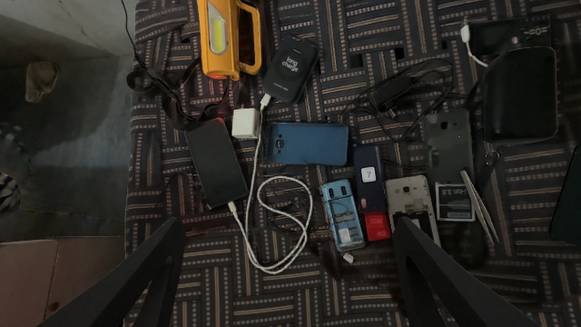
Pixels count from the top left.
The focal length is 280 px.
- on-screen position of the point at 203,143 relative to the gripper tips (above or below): Above
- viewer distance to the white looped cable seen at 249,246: 0.50 metres
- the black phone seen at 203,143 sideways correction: Left 0.16 metres
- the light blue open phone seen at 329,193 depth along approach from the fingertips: 0.27 metres
